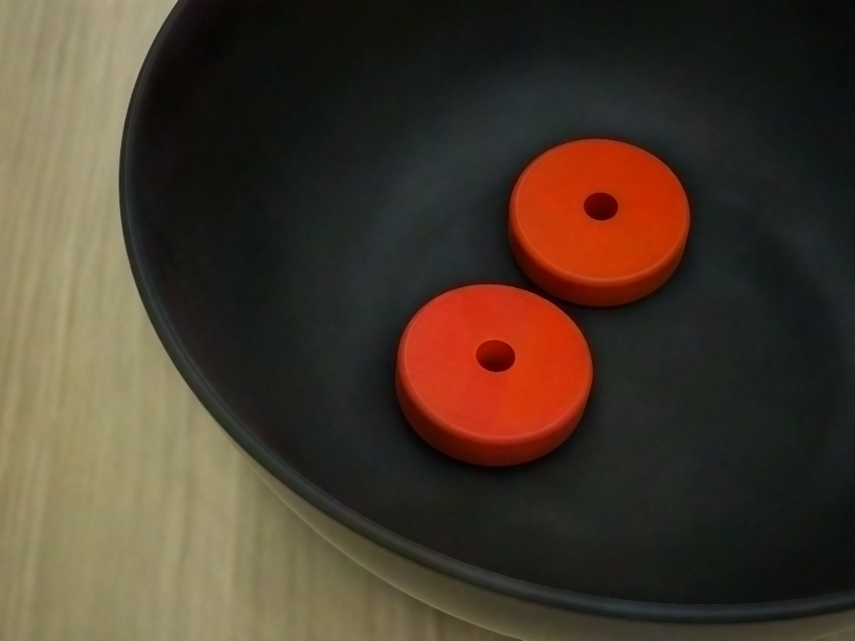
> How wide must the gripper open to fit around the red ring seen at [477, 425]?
36 mm.
